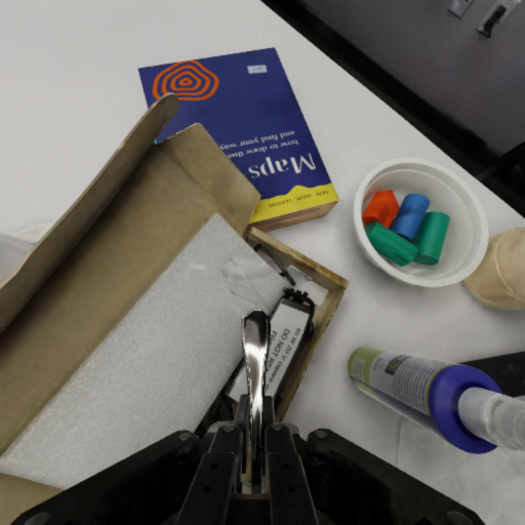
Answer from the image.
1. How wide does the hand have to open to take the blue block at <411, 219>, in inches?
About 1.2 inches
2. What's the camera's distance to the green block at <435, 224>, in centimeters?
About 29.3 centimeters
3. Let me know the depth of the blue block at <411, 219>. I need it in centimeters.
About 29.8 centimeters
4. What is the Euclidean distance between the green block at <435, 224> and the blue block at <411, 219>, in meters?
About 0.027 meters
